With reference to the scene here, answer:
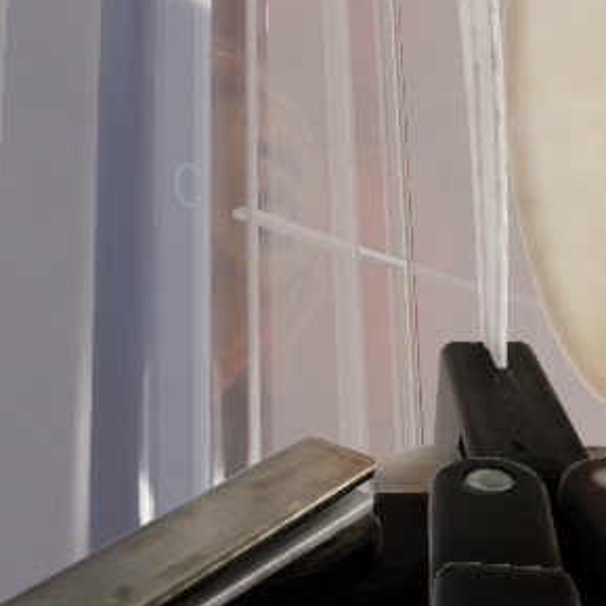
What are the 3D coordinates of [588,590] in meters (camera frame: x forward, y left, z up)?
(0.126, -0.029, -0.029)

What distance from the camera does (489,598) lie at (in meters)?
0.099

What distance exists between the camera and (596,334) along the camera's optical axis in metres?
0.242

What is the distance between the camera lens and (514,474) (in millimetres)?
126

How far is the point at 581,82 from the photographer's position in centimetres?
22.8

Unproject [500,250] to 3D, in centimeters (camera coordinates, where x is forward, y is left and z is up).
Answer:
(15.5, -2.5, 0.7)

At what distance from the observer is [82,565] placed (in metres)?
0.103

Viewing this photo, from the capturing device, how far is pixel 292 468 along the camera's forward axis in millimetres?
118

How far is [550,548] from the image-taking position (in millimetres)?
114

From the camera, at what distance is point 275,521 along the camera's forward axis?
110mm

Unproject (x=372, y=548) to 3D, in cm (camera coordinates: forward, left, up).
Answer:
(11.9, -0.7, -2.4)

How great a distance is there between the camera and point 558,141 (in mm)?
230
